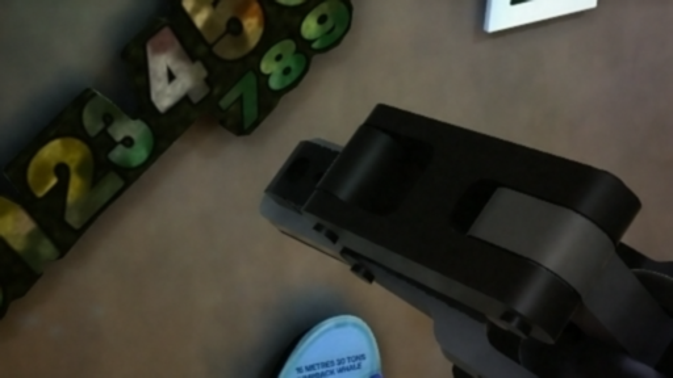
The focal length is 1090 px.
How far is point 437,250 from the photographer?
0.167 m

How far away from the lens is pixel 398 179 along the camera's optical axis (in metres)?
0.195

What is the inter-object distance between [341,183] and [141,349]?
184 mm

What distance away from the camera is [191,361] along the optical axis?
0.371 meters

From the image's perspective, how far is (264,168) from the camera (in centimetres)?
35.4

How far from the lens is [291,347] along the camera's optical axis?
1.292 ft

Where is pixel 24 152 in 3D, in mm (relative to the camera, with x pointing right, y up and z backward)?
(-84, 10, -294)

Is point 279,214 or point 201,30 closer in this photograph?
point 279,214

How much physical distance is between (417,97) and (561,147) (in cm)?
9.2

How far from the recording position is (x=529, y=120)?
0.427 meters

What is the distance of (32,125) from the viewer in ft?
0.973

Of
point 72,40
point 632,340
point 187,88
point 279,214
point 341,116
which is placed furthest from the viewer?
point 341,116

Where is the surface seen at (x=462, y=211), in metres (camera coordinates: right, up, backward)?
(0.020, -0.004, -0.171)

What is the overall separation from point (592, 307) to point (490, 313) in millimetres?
15

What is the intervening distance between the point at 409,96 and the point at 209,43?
9.3cm

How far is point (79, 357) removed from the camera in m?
0.341

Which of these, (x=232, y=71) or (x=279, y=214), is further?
(x=232, y=71)
